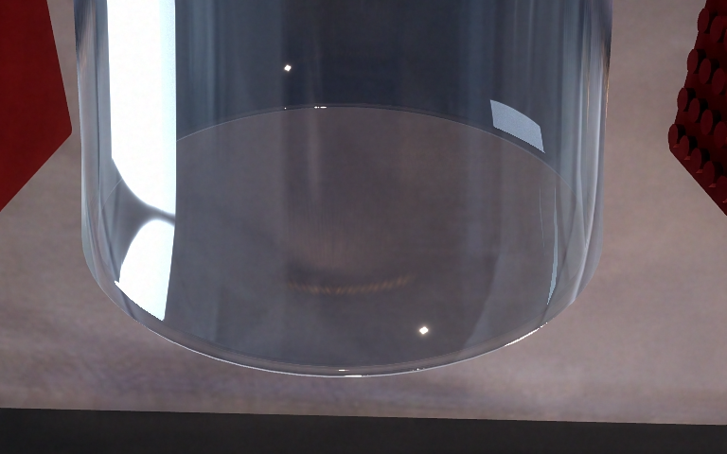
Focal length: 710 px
Q: In this picture, how far from the camera is pixel (114,427)? [millimetres]
A: 23 mm
Q: Is the gap between the camera and pixel (32,61) smaller than 200 mm?
A: Yes
Q: Which is closer to the camera if you compare pixel (718,117) and pixel (324,444)?
A: Pixel (324,444)
Q: Give me the depth of pixel (11,190). [millimetres]
A: 82 mm
Q: Where along the depth axis is pixel (700,177), counting from the camera? [millimetres]
A: 90 mm
Q: How far from pixel (324,444) is pixel (11,190)? [millimetres]
A: 72 mm
Q: What distance separates pixel (49,26) from the camera? [millimetres]
A: 91 mm
